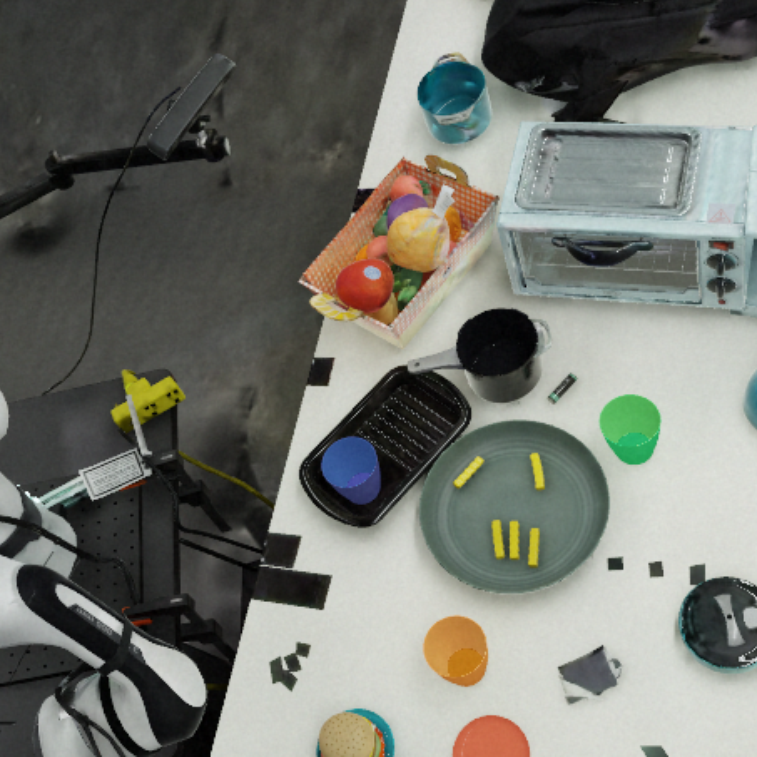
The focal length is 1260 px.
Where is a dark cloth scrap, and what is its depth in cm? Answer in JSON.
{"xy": [577, 675], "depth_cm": 153.9}
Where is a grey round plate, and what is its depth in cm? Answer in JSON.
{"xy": [580, 512], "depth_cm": 164.7}
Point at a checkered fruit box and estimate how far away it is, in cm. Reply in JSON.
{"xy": [477, 228], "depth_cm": 183.1}
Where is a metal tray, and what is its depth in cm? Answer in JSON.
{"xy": [585, 176], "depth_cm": 169.8}
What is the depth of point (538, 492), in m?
1.679
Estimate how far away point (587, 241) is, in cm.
165.2
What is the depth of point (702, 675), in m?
1.503
